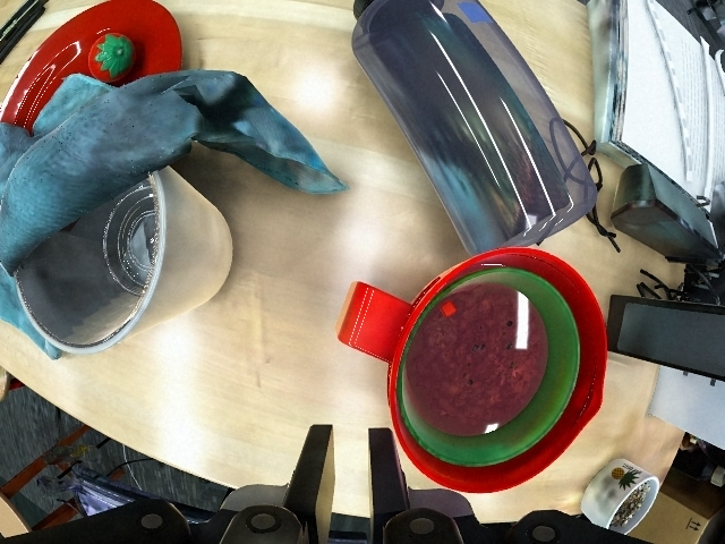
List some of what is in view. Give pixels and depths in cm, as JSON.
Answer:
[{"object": "white cup", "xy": [189, 214], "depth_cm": 13.3}, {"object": "teal cloth", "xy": [105, 125], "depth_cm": 8.5}, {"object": "green bowl", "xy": [494, 451], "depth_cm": 17.7}, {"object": "small white bowl", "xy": [607, 482], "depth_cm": 22.8}, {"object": "water bottle", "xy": [482, 172], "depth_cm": 15.7}]

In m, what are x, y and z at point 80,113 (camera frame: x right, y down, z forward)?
(-0.101, -0.057, 0.081)

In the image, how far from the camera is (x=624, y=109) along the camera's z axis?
8.29 inches

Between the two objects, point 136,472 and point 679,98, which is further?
point 136,472

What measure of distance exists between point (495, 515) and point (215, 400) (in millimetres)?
272

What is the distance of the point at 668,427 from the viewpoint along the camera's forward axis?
0.863 ft

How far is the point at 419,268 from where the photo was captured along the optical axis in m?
0.234

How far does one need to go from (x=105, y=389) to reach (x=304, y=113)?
0.277 m

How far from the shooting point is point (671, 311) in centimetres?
17.8

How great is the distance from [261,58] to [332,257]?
0.173 m

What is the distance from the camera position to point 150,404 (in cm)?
21.6

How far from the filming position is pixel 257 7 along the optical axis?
0.222 meters

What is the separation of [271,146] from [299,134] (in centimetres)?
2.8

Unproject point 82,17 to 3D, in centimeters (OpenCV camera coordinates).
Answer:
(-28.7, -26.0, 18.3)

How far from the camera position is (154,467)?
112.7cm

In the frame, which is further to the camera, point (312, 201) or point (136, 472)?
point (136, 472)

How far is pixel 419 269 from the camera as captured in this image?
0.766 feet

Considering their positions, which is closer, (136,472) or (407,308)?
(407,308)
